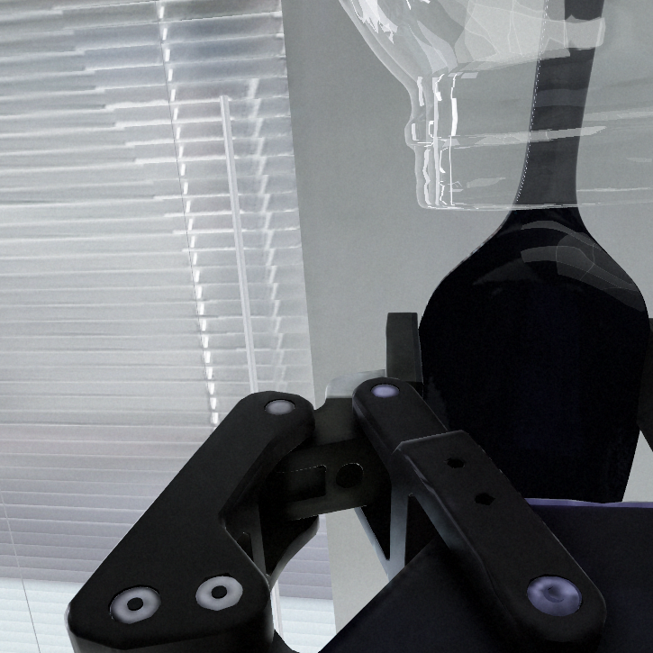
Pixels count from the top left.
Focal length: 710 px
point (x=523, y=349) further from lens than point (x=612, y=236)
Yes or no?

no

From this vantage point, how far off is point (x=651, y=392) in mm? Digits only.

151

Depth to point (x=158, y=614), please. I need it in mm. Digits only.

80

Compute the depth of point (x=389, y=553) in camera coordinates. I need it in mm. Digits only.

119

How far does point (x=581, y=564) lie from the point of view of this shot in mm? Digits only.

87

